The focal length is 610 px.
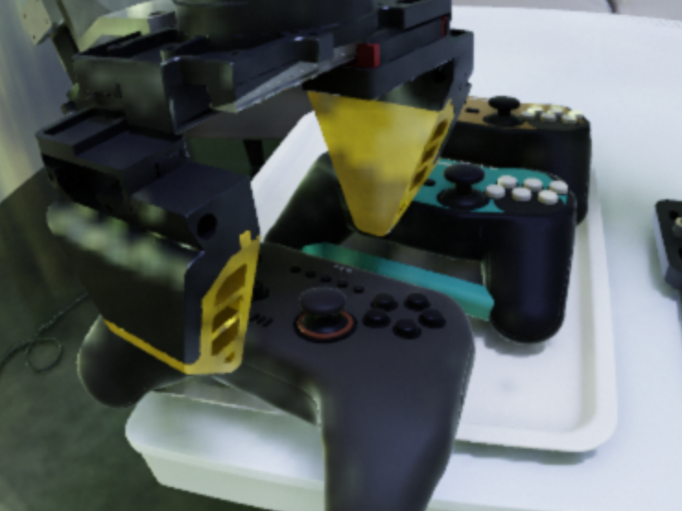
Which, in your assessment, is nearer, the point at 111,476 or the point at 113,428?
the point at 111,476

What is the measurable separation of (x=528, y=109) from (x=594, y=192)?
2.52 inches

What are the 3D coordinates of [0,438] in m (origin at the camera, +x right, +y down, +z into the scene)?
(-0.555, 0.287, 0.860)

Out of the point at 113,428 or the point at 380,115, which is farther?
the point at 113,428

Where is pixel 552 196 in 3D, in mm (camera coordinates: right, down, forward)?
(93, -27, 260)

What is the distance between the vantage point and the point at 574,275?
28.9 cm

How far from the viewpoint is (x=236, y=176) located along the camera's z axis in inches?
5.37

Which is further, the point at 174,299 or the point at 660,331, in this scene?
the point at 660,331

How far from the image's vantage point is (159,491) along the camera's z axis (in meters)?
0.761

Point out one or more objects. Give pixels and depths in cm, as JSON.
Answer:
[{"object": "dark grey controller", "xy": [306, 329], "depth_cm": 19.9}]

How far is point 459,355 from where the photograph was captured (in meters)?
0.195

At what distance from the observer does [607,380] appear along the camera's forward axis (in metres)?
0.221

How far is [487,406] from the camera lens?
9.13 inches

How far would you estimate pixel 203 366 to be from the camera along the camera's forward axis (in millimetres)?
162

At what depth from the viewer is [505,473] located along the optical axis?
0.683ft

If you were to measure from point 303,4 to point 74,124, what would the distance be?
2.79 inches

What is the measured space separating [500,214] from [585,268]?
0.210ft

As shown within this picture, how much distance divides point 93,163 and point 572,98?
0.436 metres
